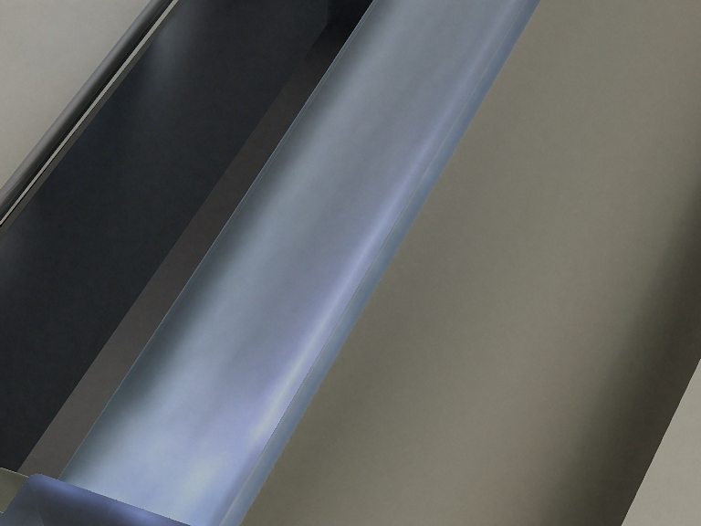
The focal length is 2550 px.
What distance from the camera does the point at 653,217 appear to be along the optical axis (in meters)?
0.906

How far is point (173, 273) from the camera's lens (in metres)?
1.119

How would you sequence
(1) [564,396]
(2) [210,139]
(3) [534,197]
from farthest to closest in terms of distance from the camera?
(2) [210,139], (1) [564,396], (3) [534,197]

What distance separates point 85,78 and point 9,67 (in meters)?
0.031

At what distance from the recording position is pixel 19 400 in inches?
39.56

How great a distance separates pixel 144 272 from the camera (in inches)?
43.51

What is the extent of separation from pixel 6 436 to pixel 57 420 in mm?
48

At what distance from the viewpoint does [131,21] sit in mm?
1038

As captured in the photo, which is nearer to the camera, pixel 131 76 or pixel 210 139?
pixel 131 76

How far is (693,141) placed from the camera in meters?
0.952

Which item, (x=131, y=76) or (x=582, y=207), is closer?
(x=582, y=207)

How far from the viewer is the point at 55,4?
1.043m

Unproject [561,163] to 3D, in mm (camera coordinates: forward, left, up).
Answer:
(691, -57, 27)

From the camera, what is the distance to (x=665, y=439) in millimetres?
878

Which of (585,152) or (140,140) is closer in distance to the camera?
(585,152)

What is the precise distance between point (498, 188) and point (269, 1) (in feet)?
1.834

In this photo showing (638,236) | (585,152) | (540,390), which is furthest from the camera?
(638,236)

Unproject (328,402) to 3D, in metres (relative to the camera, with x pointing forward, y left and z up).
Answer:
(0.510, 0.004, -0.028)

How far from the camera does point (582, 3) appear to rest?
652 millimetres

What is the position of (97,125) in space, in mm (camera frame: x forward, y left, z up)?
(997, 99, 54)

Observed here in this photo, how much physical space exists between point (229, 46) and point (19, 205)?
0.566ft

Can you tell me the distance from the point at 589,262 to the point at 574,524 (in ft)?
0.598

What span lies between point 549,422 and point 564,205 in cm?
11.5
